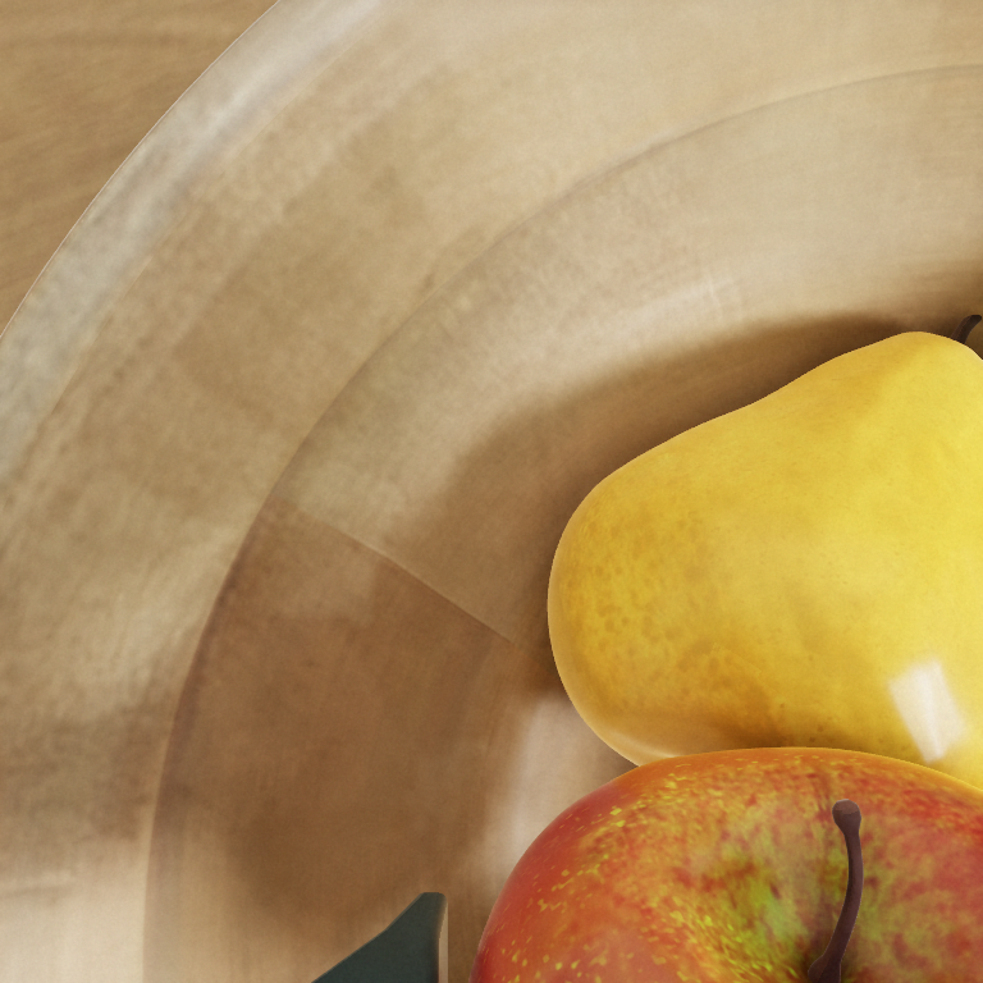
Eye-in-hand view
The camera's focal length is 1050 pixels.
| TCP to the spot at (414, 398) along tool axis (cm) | 2 |
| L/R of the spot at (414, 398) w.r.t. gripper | left |
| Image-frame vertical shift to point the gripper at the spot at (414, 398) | up |
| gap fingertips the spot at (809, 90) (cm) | 13 |
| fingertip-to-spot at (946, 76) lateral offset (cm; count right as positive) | +3 |
